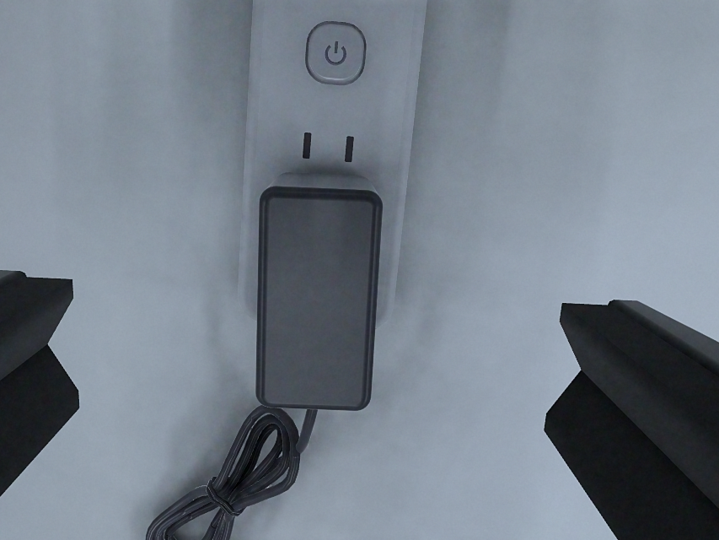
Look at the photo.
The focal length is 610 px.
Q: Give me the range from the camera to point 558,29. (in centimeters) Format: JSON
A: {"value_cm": 21}
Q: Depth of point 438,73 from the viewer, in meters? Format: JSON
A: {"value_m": 0.21}
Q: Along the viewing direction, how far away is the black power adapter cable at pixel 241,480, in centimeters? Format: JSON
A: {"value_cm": 23}
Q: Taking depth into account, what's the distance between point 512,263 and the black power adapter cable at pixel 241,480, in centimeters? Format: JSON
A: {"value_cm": 13}
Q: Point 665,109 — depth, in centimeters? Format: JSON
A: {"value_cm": 22}
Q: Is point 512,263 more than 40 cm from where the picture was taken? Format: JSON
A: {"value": false}
